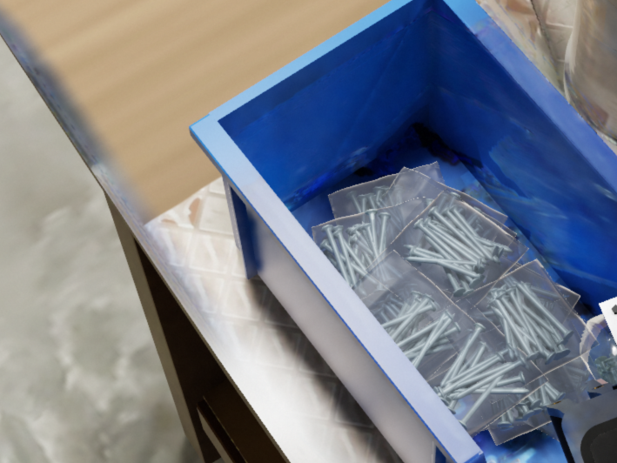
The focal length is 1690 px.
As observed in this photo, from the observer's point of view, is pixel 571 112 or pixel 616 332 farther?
pixel 571 112

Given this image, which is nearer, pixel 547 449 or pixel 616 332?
pixel 616 332

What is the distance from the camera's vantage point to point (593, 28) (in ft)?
2.898

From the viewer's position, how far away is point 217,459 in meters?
1.928

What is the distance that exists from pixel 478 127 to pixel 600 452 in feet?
1.075

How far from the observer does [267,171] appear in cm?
89.5

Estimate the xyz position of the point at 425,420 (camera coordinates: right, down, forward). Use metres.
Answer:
(0.052, 0.084, 0.747)

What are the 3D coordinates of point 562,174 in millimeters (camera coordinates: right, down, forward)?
(126, -28, 839)

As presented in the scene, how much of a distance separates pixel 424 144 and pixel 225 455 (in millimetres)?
855

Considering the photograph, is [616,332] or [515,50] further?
[515,50]

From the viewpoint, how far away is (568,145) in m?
0.812

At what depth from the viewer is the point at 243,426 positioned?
5.698ft

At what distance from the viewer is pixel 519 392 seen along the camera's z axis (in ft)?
2.756

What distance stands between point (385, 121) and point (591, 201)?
0.152m

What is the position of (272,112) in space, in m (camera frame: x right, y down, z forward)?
(-0.018, -0.060, 0.850)

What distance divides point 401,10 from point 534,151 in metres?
0.098

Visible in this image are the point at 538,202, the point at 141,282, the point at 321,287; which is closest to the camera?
the point at 321,287

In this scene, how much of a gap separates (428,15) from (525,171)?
9.6cm

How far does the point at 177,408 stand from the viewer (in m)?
1.853

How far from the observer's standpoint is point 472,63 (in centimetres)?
86.1

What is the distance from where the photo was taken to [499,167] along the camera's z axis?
911mm

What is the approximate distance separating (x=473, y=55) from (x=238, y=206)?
0.465 ft

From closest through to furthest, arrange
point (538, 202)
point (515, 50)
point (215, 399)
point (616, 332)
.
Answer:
point (616, 332)
point (515, 50)
point (538, 202)
point (215, 399)
